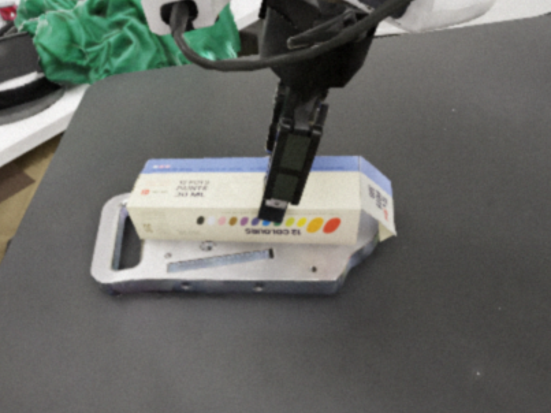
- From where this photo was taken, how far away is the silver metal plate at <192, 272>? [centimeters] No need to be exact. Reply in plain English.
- I'd say 36 cm.
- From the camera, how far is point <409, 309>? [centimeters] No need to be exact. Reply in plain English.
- About 35 cm from the camera.
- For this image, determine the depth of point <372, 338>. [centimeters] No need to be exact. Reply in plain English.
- It's roughly 33 cm from the lens.
